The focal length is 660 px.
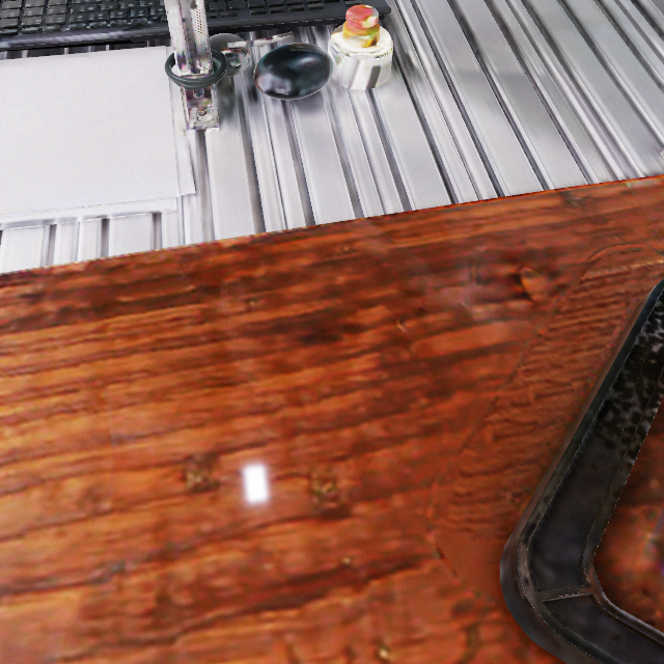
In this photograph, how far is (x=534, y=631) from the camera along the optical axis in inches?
13.28

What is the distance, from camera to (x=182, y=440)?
40.7 cm

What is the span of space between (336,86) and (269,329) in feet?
0.937

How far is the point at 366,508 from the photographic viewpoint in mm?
384

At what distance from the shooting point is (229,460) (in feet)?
1.311

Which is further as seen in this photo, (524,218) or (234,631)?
(524,218)

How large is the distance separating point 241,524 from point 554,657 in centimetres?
18.0

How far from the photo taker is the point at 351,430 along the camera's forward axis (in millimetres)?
413

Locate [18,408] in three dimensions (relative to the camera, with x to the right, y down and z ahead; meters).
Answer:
(-0.199, 0.048, 0.417)

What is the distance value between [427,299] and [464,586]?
199 millimetres

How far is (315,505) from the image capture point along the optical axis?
1.260 feet

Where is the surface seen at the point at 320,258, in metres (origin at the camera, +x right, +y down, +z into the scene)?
(-0.009, -0.055, 0.494)

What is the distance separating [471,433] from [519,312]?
0.105m

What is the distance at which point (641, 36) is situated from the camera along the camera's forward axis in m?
0.678

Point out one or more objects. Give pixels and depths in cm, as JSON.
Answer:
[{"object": "emergency stop button", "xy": [368, 45], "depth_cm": 59.3}, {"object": "black mouse", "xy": [301, 73], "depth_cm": 57.4}, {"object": "pale rectangular sheet", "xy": [154, 206], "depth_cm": 52.0}]

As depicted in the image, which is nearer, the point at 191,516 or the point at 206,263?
the point at 191,516

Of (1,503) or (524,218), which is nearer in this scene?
(1,503)

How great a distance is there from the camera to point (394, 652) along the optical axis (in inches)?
13.39
